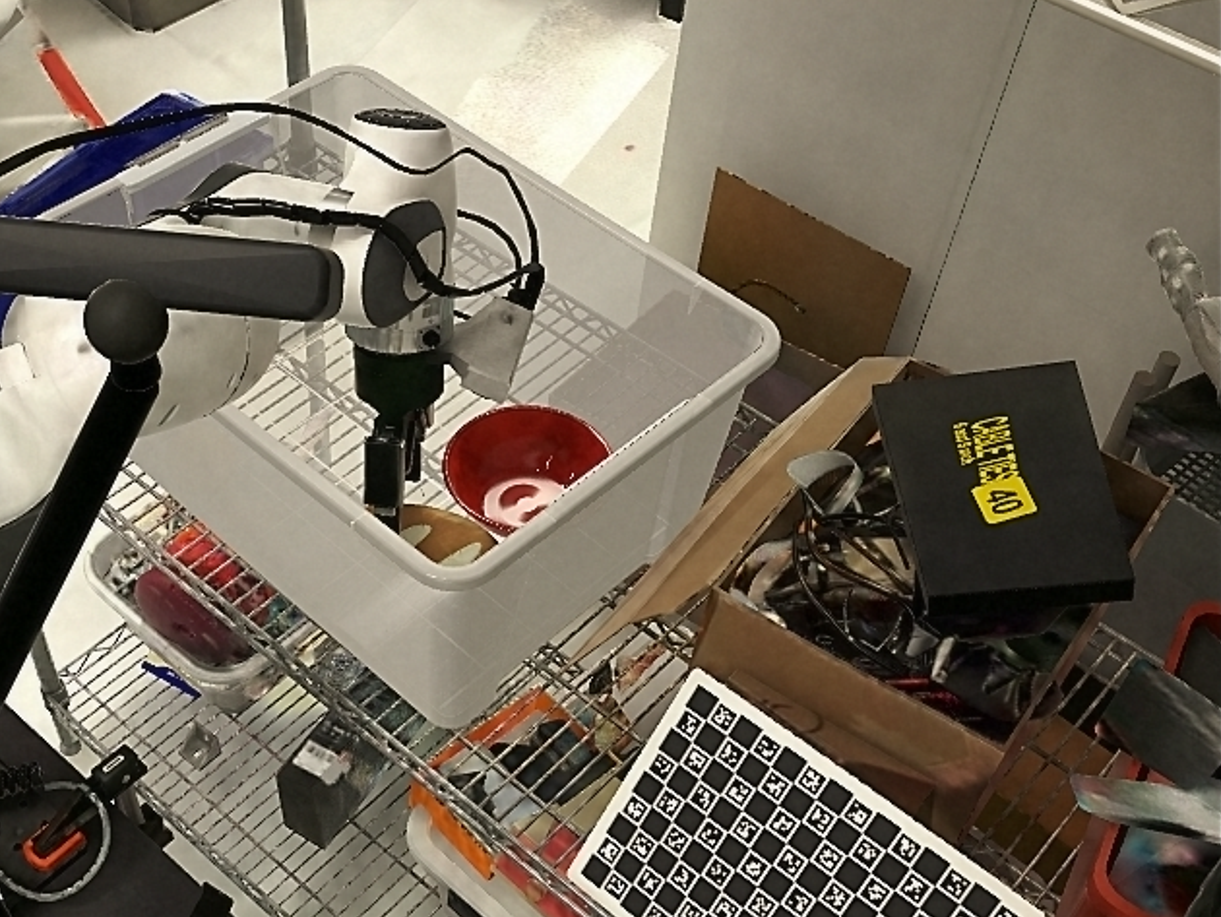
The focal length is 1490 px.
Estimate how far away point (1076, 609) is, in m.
1.145
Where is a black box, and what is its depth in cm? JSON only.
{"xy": [995, 541], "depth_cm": 104.0}
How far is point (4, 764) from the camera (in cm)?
116.9
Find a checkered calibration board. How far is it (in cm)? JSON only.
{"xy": [851, 896], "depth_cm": 106.4}
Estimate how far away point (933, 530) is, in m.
1.062
